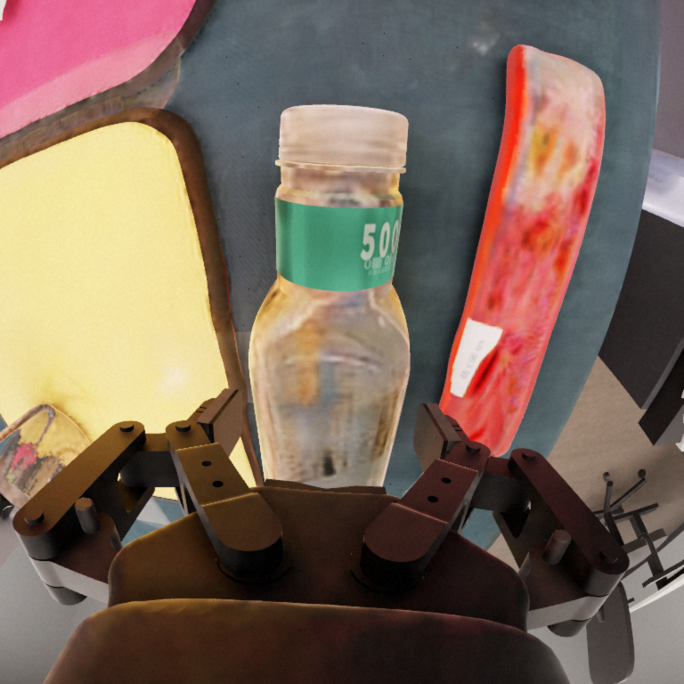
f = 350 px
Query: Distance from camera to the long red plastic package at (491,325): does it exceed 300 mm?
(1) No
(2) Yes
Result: 1
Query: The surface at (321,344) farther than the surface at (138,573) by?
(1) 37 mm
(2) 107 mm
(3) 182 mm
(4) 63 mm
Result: 4
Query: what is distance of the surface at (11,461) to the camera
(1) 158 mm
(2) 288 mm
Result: 1
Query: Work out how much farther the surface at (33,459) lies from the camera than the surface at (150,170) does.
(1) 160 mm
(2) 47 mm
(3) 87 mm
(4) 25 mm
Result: 2
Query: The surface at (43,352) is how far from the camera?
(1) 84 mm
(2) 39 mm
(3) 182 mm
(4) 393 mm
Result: 3
